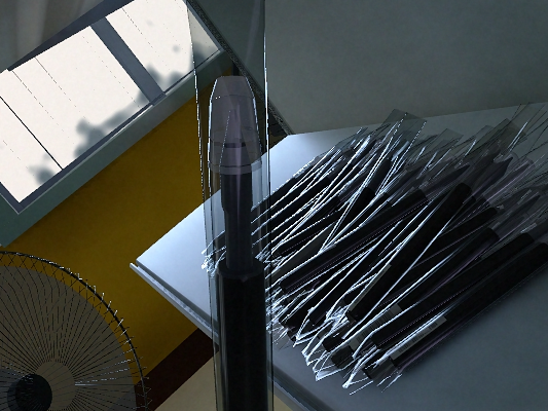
what depth is the spot at pixel (x=303, y=55) at
(Unit: centimeters) Say it as you would aloud.
Seventy-three centimetres.
Range to the spot at pixel (x=499, y=63) in centimeters? Say it as you would aloud.
Forty-nine centimetres.
Taking depth into account, what's the distance between the spot at pixel (x=303, y=55) and the spot at pixel (x=409, y=103) in centimeters? Say it as you would aloud.
Sixteen centimetres.
Length of the straight line joining the spot at pixel (x=517, y=301) and the spot at pixel (x=505, y=343) in centimeters? Say it as you would aloud.
Three centimetres.
From where the camera sits, does the spot at pixel (x=409, y=103) lie nearer than the spot at pixel (x=505, y=343)? Return a boolean.
False
Is the gap between the camera and the spot at pixel (x=393, y=81) smaller than 36 centimetres? Return a boolean.
False
How far is the spot at pixel (x=451, y=365) from me, looking through this camera in centimeters? Say it as you would aloud.
Twenty-nine centimetres.
I'd like the distance from the camera to the spot at pixel (x=517, y=301). (Unit: centimeters) Say it as you would aloud.
Thirty centimetres.
